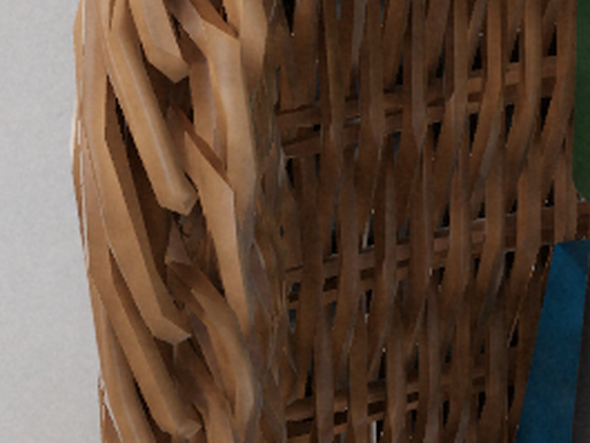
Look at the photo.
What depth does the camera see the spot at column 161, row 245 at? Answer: 13.3 cm
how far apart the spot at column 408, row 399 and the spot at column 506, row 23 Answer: 6.1 cm
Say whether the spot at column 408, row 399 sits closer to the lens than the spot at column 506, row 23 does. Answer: No
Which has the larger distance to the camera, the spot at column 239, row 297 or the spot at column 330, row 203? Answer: The spot at column 330, row 203
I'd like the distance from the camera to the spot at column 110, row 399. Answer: 13.8 cm
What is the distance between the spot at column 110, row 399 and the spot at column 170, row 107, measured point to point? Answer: 2.9 cm
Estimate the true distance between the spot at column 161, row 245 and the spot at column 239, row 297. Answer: 0.9 cm
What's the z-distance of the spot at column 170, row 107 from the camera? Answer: 12.7 cm
